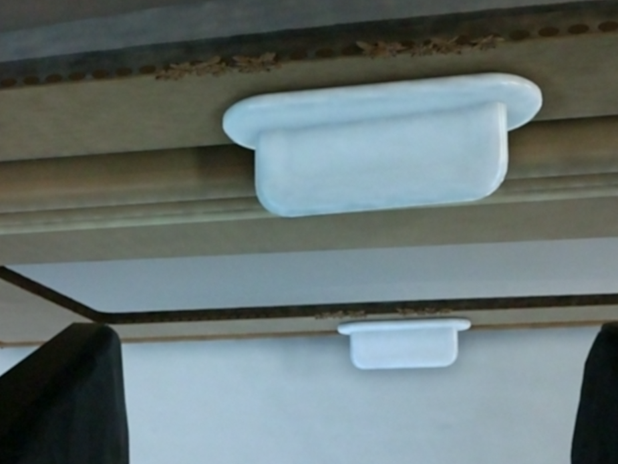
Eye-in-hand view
The point at x=617, y=135 and the point at x=545, y=350: which of them is farther from the lens? Answer: The point at x=545, y=350
From the camera's point of view, is the point at x=273, y=428 more than 20 cm away? Reply YES or NO. Answer: YES
Report the depth value at the point at x=399, y=414. Answer in centimetres. Answer: About 24.5 cm
Determine the distance from the point at x=399, y=414 to the point at x=387, y=446. Answer in centimetres. Answer: About 1.0 cm
Would you say the point at x=573, y=201 is behind the point at x=387, y=446, depth-wise, from the camera's view? Reply YES or NO. Answer: NO
How far away from the viewer does the point at x=109, y=458 sit, in centimetres? Answer: About 8.6 cm
What's the spatial distance between the point at x=617, y=135 and the point at x=109, y=458, in centimetres? Answer: About 7.7 cm
distance the point at x=273, y=428 and the point at x=545, y=350
Answer in centimetres. Answer: About 9.0 cm
